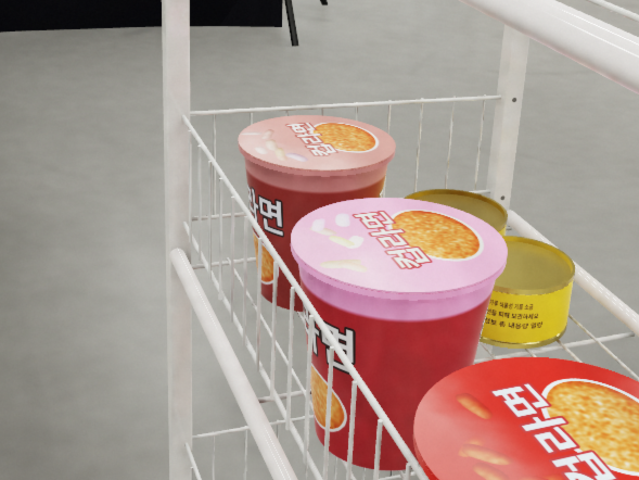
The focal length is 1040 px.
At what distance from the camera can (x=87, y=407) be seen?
1112 millimetres

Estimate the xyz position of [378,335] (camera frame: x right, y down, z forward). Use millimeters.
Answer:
(26, 43, 471)

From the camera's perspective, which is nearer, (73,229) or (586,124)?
(73,229)

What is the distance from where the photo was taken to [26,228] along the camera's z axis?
4.906ft

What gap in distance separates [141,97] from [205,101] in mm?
124

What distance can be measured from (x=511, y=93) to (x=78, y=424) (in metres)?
0.588

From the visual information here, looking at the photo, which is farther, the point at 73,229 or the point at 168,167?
the point at 73,229

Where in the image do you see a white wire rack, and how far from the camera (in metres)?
(609,51), 0.207 metres

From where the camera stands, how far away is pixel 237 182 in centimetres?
168.8

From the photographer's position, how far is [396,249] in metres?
0.487

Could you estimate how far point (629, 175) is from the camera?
5.964 feet

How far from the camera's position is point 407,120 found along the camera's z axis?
2029 mm

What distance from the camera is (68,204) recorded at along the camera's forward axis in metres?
1.577

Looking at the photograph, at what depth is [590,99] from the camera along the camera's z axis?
2233mm

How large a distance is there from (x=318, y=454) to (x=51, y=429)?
268 mm

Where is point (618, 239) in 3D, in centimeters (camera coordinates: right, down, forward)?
(45.7, 0.0, 156.3)

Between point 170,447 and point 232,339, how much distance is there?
0.463 metres

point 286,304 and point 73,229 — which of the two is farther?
point 73,229
